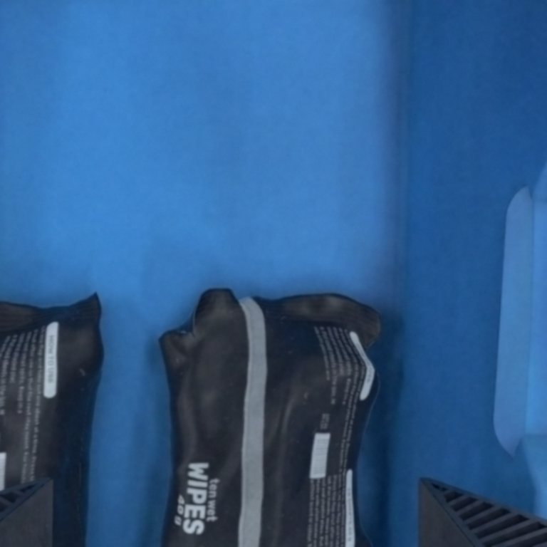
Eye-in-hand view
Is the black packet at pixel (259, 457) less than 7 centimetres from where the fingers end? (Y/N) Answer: Y
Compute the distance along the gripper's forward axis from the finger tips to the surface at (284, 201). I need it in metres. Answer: approx. 0.067 metres
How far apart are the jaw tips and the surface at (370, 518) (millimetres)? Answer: approx. 92 millimetres
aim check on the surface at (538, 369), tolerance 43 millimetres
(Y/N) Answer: N
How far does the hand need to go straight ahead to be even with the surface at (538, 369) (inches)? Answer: approx. 0.3 inches
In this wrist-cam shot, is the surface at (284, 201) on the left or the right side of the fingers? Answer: right
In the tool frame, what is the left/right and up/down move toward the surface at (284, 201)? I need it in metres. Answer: right by 0.013 metres; up by 0.092 metres
